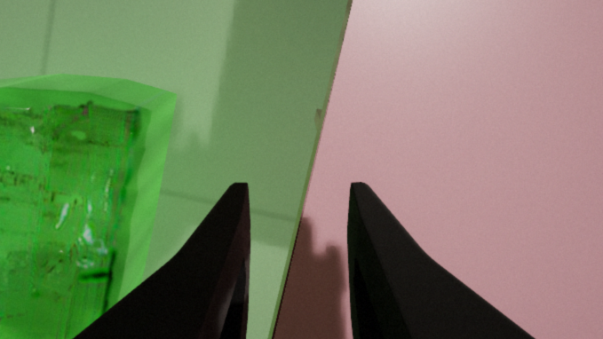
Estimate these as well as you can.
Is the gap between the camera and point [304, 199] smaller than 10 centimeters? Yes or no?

no

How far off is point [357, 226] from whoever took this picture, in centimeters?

approximately 11.2 centimeters

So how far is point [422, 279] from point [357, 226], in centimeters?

approximately 2.7 centimeters

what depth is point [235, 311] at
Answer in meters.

approximately 0.116 meters

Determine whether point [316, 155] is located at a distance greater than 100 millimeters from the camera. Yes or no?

yes

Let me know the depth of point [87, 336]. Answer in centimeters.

approximately 7.3 centimeters

